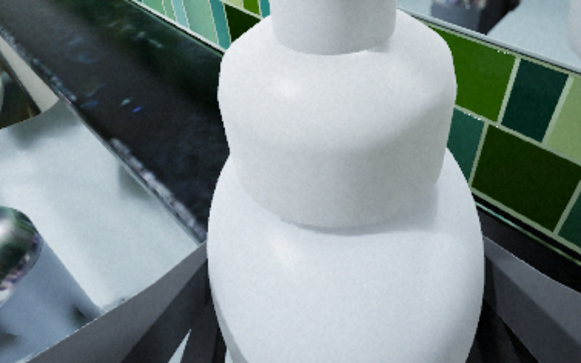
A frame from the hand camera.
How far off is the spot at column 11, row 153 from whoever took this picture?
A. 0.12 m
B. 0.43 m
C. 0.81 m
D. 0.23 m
B
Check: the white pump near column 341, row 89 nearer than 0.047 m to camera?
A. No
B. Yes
A
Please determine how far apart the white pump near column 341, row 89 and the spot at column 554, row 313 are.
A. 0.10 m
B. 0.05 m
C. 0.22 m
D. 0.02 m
B
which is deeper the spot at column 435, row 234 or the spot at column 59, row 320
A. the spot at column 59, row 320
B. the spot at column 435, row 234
A
